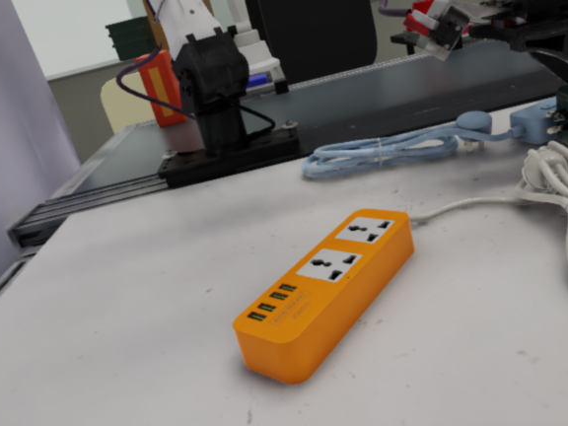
the spot at (379, 142) or the orange power strip @ (278, 323) farther away = The spot at (379, 142)
measured depth of the spot at (80, 248) = 56cm
the spot at (137, 386) depth = 32cm
est. distance the orange power strip @ (278, 323) to the spot at (110, 405) = 12cm
proximity winner the spot at (390, 94) vs the spot at (423, 199) = The spot at (423, 199)
shallower of the spot at (14, 352) and the spot at (110, 405) = The spot at (110, 405)
the spot at (80, 248) / the spot at (137, 386) distance = 28cm
point-to-point distance the spot at (390, 94)–the spot at (379, 142) = 34cm
